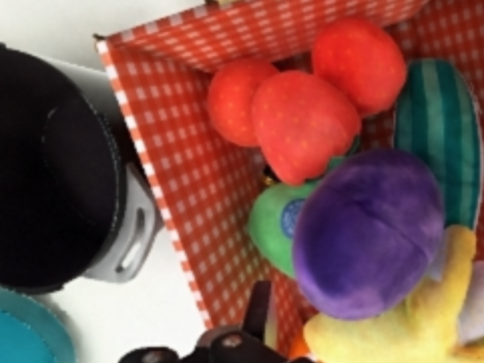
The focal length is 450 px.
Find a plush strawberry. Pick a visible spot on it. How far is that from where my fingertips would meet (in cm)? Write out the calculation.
Where the fingertips would meet: at (393, 286), depth: about 17.1 cm
Plush strawberry: at (322, 131), depth: about 20.5 cm
Ahead = object depth - fingertip depth = 20.5 - 17.1 = 3.4 cm
Right of the fingertips: about -2.5 cm
Down from the fingertips: about -6.5 cm
Total distance = sqrt(ahead^2 + right^2 + down^2) = sqrt(3.4^2 + (-2.5)^2 + (-6.5)^2) = 7.7 cm
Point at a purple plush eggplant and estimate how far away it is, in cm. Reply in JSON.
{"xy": [336, 239], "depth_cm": 18.6}
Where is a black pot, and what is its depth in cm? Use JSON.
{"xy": [49, 151], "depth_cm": 29.5}
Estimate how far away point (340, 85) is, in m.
0.227
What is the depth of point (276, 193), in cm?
25.1
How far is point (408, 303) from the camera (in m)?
0.236
